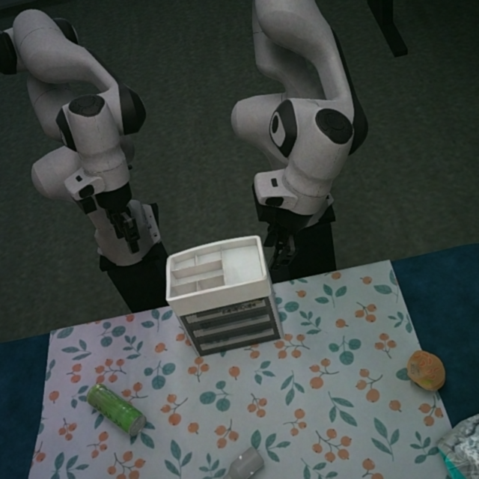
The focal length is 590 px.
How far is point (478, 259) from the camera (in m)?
1.463
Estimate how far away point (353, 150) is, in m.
1.093
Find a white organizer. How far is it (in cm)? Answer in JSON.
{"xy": [238, 313], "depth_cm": 132.5}
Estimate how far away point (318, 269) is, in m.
1.771
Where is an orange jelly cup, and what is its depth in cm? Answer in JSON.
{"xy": [424, 367], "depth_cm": 126.1}
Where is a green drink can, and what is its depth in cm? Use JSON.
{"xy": [107, 401], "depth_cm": 135.7}
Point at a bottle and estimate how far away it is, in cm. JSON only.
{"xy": [253, 458], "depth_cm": 122.3}
